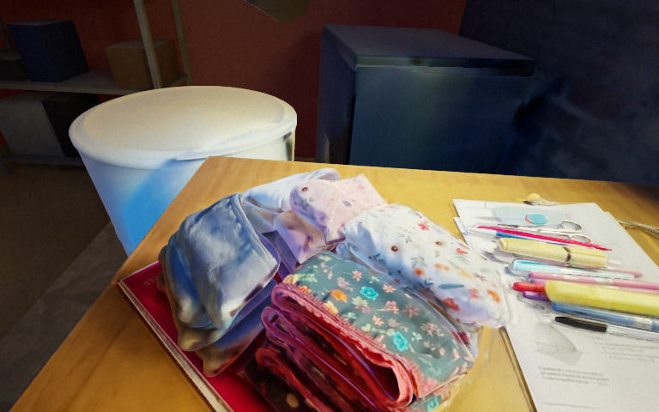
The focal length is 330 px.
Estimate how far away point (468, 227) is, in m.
0.452
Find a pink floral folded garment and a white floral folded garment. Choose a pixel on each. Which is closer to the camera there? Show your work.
Pink floral folded garment: pixel (330, 204), depth ≈ 29.1 cm
White floral folded garment: pixel (442, 258), depth ≈ 25.8 cm
Compare the depths: 25.8 < 29.1
Answer: white floral folded garment
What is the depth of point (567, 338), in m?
0.316
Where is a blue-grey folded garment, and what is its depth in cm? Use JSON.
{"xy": [179, 275], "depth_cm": 26.7}
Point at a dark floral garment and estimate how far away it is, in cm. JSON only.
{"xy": [312, 396], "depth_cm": 22.1}
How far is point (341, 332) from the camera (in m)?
0.198
